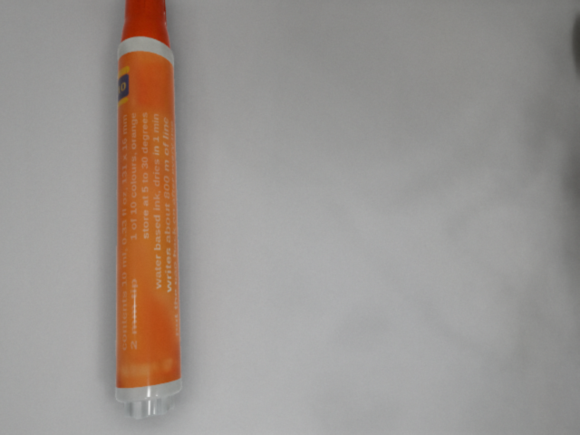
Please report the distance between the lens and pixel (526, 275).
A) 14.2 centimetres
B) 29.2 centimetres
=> A
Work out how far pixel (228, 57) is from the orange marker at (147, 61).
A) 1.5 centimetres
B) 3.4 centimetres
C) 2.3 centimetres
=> B
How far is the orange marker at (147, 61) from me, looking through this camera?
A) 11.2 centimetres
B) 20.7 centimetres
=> A
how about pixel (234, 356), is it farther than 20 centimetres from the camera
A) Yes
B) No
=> B
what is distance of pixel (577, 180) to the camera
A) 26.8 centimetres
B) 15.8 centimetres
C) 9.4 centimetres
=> B
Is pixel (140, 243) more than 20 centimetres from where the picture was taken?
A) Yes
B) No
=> B
